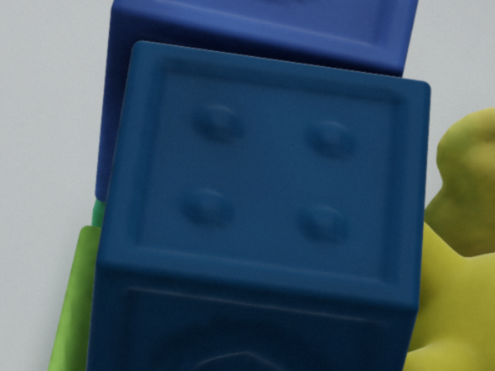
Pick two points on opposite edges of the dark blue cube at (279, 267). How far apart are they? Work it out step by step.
Real size ≈ 5.4 cm
Endpoints: (98, 242), (420, 288)
Size in pixels = sqrt((420 - 98)^2 + (288 - 242)^2) = 325 px
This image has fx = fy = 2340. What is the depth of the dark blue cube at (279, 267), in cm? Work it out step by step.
Distance = focal length * real size / size in pixels = 2340 * 5.4 / 325 = 38.9 cm
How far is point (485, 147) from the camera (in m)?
0.50
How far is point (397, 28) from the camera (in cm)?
43.0
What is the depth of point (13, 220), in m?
0.53
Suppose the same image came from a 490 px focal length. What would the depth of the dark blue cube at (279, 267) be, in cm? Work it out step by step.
Distance = focal length * real size / size in pixels = 490 * 5.4 / 325 = 8.1 cm
